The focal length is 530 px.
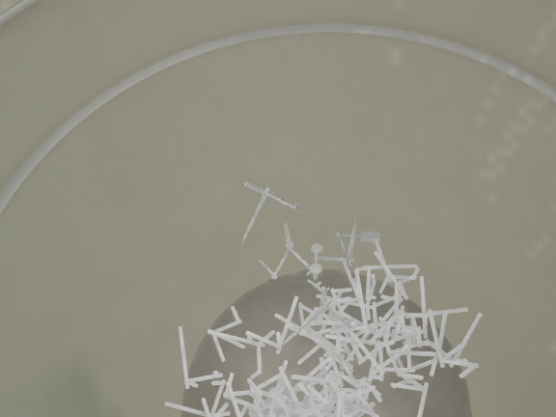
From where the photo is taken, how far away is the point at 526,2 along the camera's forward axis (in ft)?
1.48

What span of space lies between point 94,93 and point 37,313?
0.22m

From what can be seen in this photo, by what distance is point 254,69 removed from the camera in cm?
57.6

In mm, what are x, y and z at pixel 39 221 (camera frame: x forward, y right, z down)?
(508, -226, 12)

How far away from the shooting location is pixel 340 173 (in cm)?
72.3

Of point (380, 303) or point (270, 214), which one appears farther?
point (270, 214)

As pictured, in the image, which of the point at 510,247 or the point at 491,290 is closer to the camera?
the point at 510,247

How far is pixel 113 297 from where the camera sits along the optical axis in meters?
0.65

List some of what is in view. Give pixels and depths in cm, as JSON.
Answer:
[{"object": "white runner", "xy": [265, 194], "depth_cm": 65.7}]

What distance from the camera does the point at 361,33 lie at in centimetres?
53.0

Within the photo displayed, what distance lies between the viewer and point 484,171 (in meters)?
0.60

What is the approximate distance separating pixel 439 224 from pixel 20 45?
53.2 centimetres

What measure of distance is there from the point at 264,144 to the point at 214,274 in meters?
0.26

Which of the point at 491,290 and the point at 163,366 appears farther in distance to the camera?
the point at 163,366

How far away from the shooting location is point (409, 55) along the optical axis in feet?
1.77

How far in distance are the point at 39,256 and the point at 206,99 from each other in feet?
0.77

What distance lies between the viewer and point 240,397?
0.73m

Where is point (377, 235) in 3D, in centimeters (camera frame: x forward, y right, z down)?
(64.8, 12.2, 3.2)
